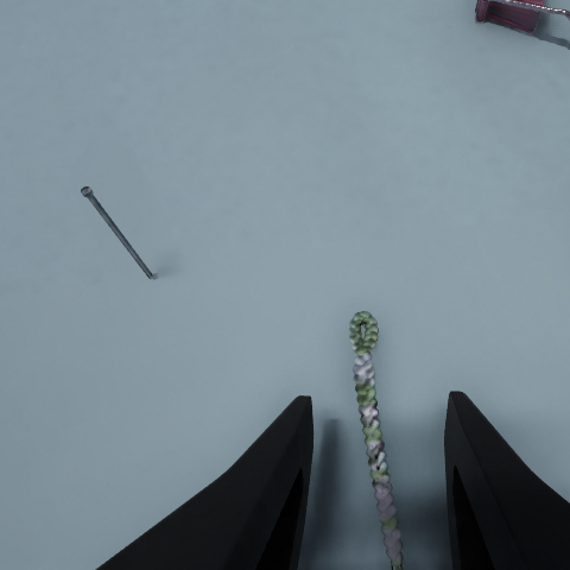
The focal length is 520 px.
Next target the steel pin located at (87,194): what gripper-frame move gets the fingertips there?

6.6 centimeters to the left, 4.1 centimeters up, 2.2 centimeters forward

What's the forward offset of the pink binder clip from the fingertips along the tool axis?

About 12.0 centimeters

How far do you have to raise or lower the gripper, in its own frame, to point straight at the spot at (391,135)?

3.8 centimeters up

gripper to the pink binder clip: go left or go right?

Right

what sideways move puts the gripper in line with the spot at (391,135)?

0.1 centimeters to the right

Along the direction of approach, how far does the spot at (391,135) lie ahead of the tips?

About 8.7 centimeters

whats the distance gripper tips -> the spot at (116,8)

About 18.0 centimeters

